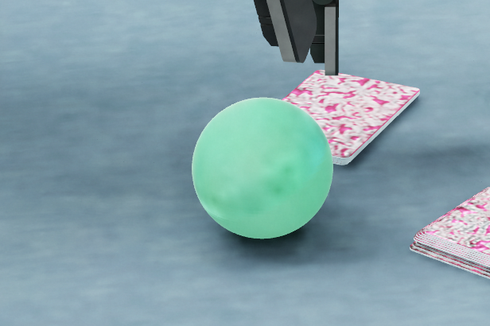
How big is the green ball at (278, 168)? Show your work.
Real size ≈ 6.3 cm
Endpoints: (191, 168), (333, 168)
Size in the image = 333 - 191 = 142 px
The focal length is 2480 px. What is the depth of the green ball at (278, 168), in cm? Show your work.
Depth = focal length * real size / size in the image = 2480 * 6.3 / 142 = 110.0 cm
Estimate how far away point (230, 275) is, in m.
1.089
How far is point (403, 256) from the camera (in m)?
1.108
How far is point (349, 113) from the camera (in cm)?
123.4
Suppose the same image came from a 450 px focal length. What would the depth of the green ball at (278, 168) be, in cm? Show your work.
Depth = focal length * real size / size in the image = 450 * 6.3 / 142 = 20.0 cm
